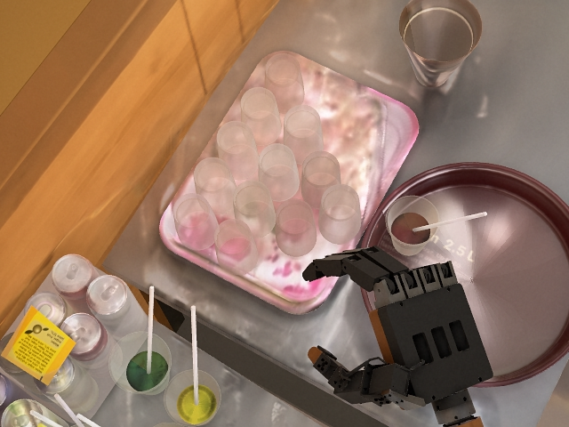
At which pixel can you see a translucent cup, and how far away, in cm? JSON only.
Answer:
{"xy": [273, 170], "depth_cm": 144.0}

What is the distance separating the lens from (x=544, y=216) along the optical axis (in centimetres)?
148.4

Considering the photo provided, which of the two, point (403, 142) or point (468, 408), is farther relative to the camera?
point (403, 142)

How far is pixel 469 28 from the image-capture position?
1.486 metres

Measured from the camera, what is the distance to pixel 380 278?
118.4cm

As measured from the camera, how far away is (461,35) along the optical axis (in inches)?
59.52

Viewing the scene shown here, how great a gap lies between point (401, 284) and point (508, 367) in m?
0.310

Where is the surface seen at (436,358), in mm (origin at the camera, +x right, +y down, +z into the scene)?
(173, 164, 1183)

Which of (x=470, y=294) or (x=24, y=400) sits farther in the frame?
(x=470, y=294)

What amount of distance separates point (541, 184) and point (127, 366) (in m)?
0.624

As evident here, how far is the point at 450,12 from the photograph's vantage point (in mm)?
1500

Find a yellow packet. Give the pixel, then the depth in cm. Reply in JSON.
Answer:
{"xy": [47, 338], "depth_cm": 130.0}

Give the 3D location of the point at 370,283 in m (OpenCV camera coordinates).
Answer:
(0.098, 0.080, 1.187)

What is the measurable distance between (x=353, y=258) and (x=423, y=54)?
469 millimetres

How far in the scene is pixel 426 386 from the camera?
1162mm

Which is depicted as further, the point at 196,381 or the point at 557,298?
the point at 557,298

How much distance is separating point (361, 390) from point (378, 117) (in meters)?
0.530

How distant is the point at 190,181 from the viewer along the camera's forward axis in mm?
1521

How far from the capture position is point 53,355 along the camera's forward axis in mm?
1293

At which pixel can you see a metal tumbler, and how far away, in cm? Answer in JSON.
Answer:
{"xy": [430, 37], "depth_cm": 154.8}
